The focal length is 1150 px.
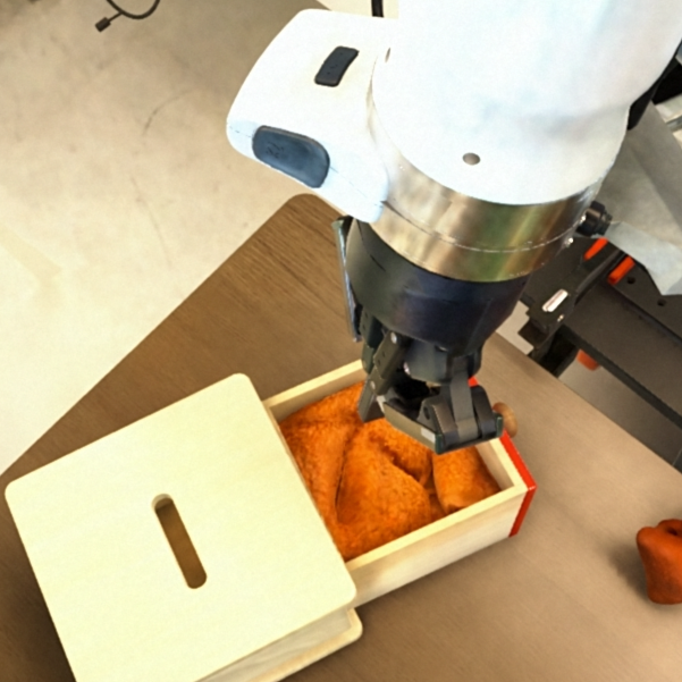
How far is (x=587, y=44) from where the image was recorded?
0.312 metres

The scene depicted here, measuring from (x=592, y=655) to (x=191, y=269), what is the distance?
1.061m

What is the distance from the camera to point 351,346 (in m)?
0.782

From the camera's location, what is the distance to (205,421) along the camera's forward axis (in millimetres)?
648

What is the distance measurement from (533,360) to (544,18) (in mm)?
509

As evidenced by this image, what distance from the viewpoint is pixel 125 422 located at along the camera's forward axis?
0.772 m

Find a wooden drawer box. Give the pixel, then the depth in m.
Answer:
(133,553), 0.619 m

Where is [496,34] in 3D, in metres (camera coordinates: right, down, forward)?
(0.042, -0.083, 0.316)

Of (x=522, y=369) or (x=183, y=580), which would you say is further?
(x=522, y=369)

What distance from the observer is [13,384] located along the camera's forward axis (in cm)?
158.1

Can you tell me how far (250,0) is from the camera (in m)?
1.843

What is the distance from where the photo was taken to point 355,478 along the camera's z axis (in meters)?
0.668

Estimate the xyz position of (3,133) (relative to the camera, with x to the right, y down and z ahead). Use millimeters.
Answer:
(-517, -319, 1765)

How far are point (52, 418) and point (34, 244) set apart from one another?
0.916 feet

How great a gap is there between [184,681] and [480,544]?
0.678ft

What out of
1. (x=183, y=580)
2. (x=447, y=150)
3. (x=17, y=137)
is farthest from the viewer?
(x=17, y=137)

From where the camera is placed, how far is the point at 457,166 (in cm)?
36.4

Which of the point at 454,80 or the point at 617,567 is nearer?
the point at 454,80
